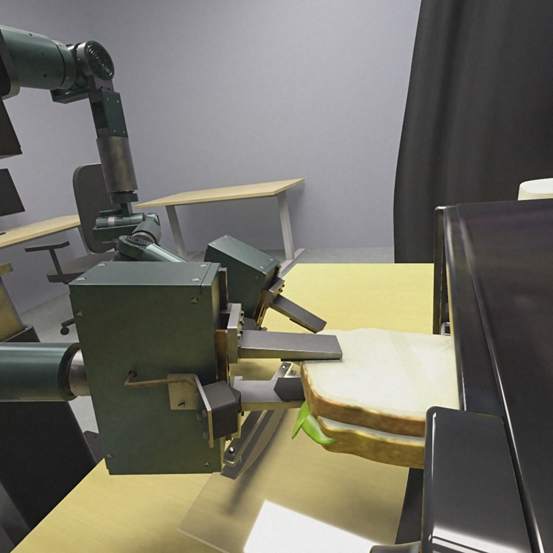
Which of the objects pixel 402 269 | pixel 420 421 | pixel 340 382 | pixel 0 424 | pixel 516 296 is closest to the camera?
pixel 516 296

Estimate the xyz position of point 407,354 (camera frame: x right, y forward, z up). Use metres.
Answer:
(0.093, 0.235, -0.055)

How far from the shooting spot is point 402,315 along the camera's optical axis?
555mm

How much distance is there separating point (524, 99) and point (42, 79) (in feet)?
3.457

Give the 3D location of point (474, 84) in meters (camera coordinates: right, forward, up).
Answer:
(0.520, 0.873, 0.503)

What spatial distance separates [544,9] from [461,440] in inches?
42.50

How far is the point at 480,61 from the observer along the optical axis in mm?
854

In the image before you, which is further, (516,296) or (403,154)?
(403,154)

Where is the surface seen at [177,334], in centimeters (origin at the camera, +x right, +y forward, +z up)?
(-6.1, 20.5, -3.5)

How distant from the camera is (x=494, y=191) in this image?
90.7cm

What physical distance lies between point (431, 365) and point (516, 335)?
10.2 centimetres

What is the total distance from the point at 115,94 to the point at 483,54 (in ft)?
2.945

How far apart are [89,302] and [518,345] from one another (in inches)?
8.35

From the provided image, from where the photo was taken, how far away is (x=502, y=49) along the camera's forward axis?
81.2 cm

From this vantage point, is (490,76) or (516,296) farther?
(490,76)

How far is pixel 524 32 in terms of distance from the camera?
78.2cm

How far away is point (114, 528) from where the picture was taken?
29.2cm

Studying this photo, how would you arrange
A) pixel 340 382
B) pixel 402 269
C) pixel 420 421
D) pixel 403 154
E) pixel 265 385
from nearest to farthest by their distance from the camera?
1. pixel 420 421
2. pixel 340 382
3. pixel 265 385
4. pixel 402 269
5. pixel 403 154

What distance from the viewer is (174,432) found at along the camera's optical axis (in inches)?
9.12

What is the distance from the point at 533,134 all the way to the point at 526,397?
968 mm

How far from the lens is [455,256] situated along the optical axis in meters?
0.214

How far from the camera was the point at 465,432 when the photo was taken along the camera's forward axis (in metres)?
0.094

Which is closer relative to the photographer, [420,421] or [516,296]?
[516,296]
